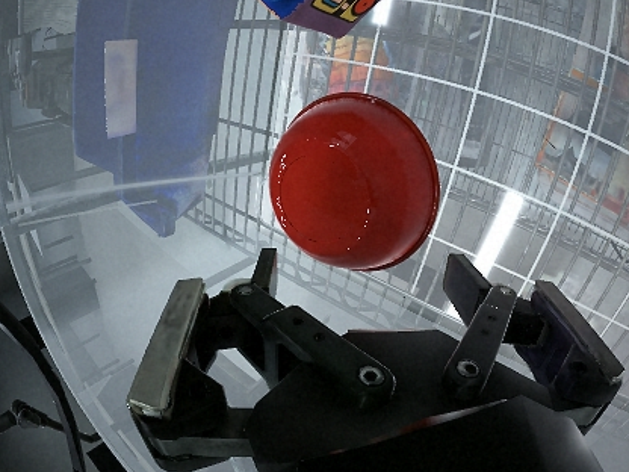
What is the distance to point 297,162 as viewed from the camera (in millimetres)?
242

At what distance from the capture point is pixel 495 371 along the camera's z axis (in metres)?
0.080

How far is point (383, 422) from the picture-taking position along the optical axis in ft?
0.217

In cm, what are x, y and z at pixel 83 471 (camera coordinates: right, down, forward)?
(-8.6, 8.9, 8.2)

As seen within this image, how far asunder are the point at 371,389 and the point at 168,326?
2.25 inches

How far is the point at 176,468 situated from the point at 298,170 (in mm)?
209

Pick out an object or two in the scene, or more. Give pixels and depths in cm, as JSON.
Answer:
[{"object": "red bowl", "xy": [327, 201], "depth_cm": 23.8}]

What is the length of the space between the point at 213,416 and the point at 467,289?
11.5 cm

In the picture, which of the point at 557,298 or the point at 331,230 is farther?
the point at 331,230

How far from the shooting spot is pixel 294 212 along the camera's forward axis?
259 millimetres

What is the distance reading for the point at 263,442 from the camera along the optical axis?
62 millimetres

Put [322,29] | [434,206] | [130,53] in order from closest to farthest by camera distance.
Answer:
1. [130,53]
2. [322,29]
3. [434,206]

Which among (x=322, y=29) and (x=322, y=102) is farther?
(x=322, y=102)

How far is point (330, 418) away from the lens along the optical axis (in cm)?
6.8

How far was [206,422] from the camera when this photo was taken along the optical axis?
6.6 centimetres

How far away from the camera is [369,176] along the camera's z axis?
0.710ft

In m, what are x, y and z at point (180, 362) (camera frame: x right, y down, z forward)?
(-0.035, 0.033, 0.077)

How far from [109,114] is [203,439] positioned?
21.3 centimetres
